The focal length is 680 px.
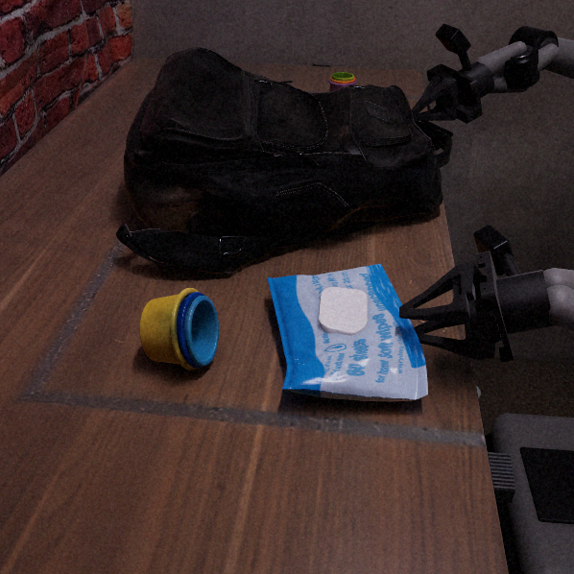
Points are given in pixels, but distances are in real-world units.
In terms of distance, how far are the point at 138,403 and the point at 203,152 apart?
0.361 metres

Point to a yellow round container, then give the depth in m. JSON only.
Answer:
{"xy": [165, 345], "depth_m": 0.701}

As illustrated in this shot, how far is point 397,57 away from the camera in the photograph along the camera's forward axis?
170.5cm

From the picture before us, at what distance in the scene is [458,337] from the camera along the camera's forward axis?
79.4 centimetres

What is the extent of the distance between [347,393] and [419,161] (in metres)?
0.429

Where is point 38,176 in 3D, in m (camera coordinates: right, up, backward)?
(-0.419, 0.187, -1.152)

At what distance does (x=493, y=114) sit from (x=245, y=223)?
109.2cm

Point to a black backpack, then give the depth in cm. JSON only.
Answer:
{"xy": [325, 175], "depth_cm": 90.1}

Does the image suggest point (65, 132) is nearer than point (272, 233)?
No

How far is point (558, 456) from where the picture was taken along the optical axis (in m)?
1.515

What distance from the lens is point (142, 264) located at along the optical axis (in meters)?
0.920

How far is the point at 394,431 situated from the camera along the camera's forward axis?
2.187 feet

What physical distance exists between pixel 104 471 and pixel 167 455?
0.191 feet

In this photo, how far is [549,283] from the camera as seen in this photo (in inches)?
26.11

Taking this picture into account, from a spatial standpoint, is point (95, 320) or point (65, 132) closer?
point (95, 320)

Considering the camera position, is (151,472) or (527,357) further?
(527,357)

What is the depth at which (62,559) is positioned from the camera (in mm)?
545

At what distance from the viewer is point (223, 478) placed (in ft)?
2.019

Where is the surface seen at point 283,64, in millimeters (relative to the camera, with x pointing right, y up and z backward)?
(-9, 566, -1737)

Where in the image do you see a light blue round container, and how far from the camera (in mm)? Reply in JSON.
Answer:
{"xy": [202, 326], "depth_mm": 761}
